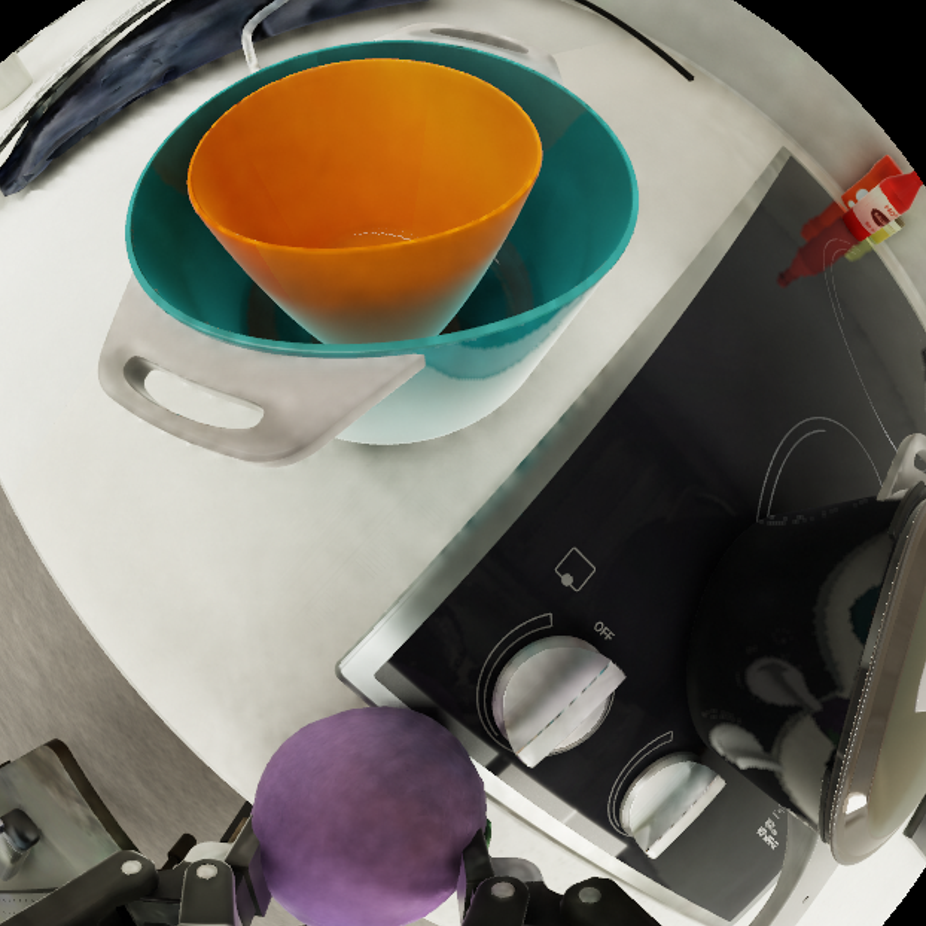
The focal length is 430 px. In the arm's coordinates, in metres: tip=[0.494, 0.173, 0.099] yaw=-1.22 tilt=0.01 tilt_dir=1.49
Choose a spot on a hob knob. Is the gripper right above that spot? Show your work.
Hob knob: pixel (572, 675)
Where the gripper would land: (374, 786)
Offset right in the picture ≈ 0.063 m
Offset up in the picture ≈ 0.048 m
Picture right, in the arm's axes = (cos(yaw), sin(yaw)) = (cos(-1.22), sin(-1.22)) = (0.344, -0.939)
Picture up, in the arm's axes = (-sin(yaw), cos(yaw)) = (0.939, 0.344)
Move = offset right × picture right + offset up × picture up = 0.063 × (0.344, -0.939) + 0.048 × (0.939, 0.344) = (0.067, -0.043) m
Target = tip + move = (0.494, 0.173) + (0.067, -0.043) = (0.561, 0.130) m
Distance to move = √(0.067² + (-0.043)²) = 0.080 m
Lined up (within 0.02 m)? 0.080 ≥ 0.02, so no
